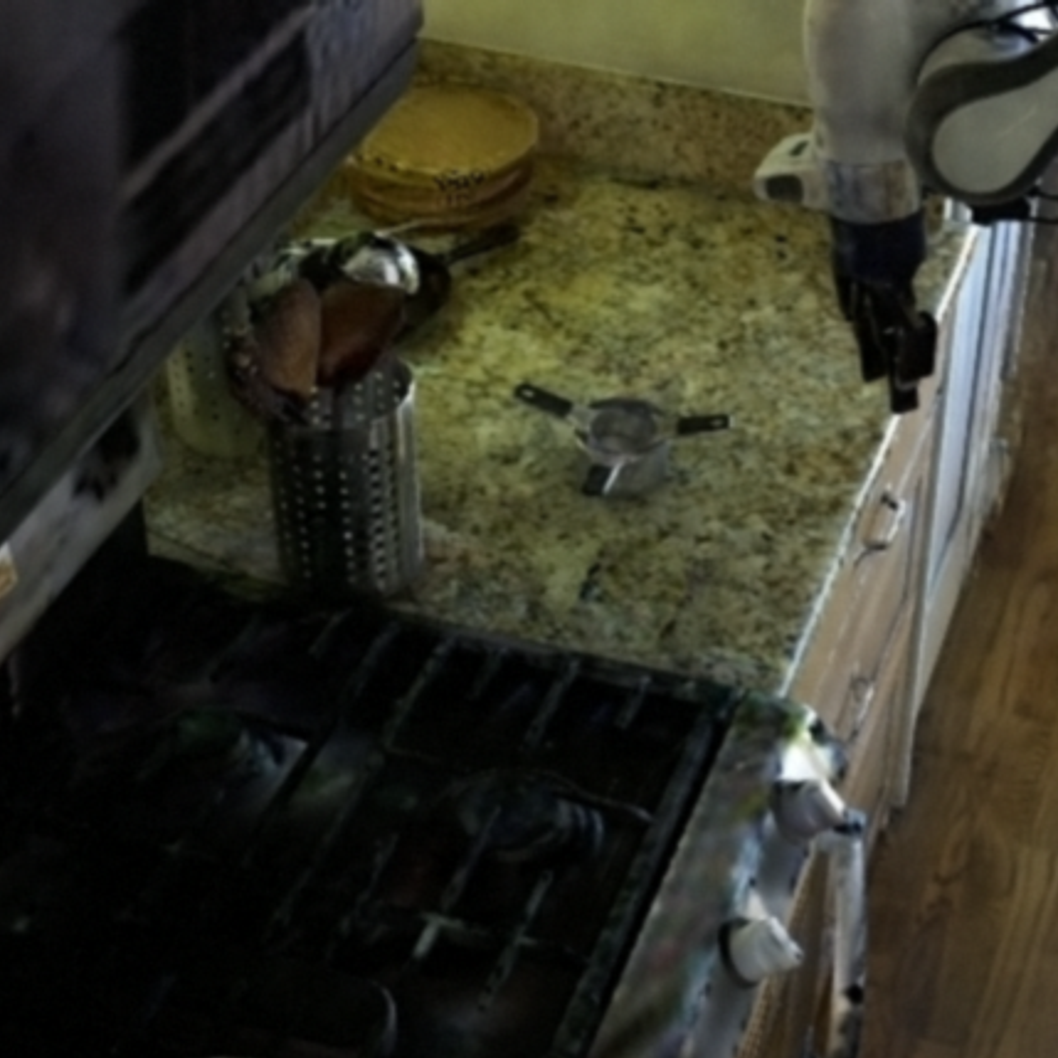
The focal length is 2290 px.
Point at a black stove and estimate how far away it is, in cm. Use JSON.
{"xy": [578, 1014], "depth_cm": 151.3}
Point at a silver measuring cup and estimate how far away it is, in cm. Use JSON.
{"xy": [605, 472], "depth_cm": 192.5}
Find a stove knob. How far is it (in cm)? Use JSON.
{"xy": [775, 953], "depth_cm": 157.9}
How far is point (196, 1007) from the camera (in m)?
1.53
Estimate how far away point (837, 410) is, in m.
2.10
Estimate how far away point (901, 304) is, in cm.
171.9
